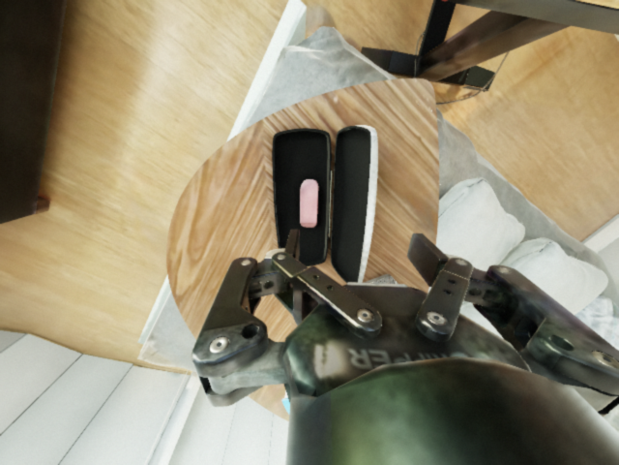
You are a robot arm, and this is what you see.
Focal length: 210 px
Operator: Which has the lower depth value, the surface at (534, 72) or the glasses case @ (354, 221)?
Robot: glasses case @ (354, 221)
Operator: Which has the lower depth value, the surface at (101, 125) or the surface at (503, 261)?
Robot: surface at (503, 261)
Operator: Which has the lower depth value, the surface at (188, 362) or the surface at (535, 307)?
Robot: surface at (535, 307)
